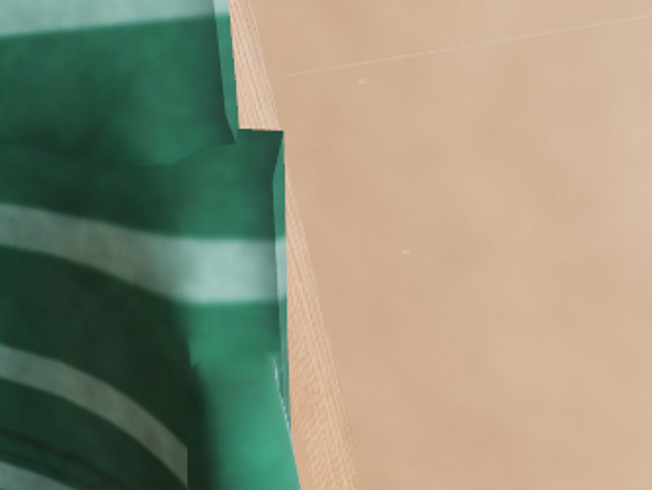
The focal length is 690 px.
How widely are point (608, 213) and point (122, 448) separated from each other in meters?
0.514

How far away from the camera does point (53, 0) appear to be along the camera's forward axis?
9.0 centimetres

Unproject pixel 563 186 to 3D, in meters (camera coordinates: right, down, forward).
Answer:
(0.188, -0.048, 0.557)

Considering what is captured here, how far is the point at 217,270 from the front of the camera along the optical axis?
85 mm

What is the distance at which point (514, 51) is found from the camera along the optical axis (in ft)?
1.744

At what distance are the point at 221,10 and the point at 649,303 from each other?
1.820 feet

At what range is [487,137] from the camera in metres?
0.570

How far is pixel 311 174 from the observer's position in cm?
67.0

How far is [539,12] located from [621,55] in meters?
0.066

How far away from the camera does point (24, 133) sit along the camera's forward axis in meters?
0.097

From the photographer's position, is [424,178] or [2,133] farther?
[424,178]

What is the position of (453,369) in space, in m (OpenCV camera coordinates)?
(0.123, 0.120, 0.683)

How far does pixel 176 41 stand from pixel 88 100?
0.60 inches

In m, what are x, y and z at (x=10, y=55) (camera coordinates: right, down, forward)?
(-0.045, -0.027, 0.094)

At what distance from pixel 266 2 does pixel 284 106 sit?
97mm

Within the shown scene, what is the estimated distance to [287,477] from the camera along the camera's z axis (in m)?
0.075

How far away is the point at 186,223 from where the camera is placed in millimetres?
87

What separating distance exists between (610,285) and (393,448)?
1.021ft

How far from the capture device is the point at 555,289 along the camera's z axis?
1.960 ft
